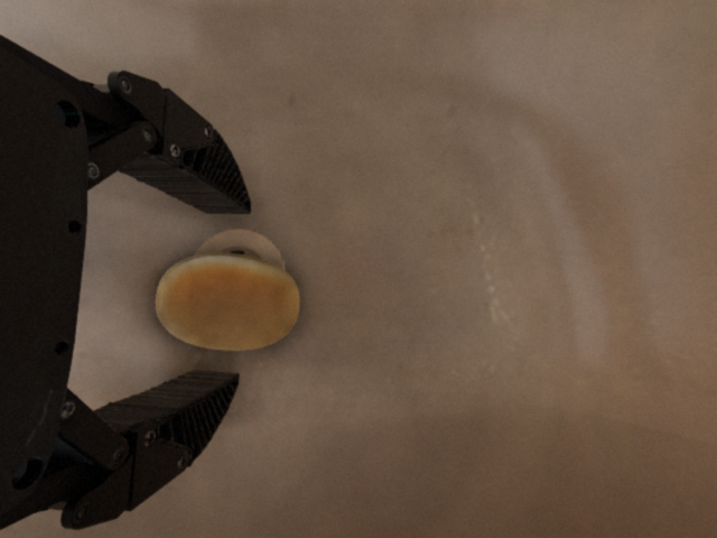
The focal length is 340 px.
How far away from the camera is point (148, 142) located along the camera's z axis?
4.21 inches

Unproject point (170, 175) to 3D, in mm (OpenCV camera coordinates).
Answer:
(-72, -36, 129)

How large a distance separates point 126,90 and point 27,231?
0.059 meters

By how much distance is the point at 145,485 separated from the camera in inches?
4.33

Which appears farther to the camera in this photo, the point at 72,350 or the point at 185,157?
the point at 185,157

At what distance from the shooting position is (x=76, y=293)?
0.071 metres

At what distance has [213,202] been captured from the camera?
0.534 feet

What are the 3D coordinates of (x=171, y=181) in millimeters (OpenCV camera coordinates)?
(-75, -35, 135)

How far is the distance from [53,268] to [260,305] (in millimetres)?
123

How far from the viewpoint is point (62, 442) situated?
0.088 metres

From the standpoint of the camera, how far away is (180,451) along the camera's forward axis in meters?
0.128

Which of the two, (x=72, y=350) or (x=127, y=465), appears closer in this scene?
(x=72, y=350)

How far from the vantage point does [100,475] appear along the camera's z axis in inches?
3.79

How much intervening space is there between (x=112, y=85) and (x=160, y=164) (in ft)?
0.092

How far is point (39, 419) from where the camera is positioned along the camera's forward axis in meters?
0.064

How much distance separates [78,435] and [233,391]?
8.5 cm

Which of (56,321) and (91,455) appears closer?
(56,321)
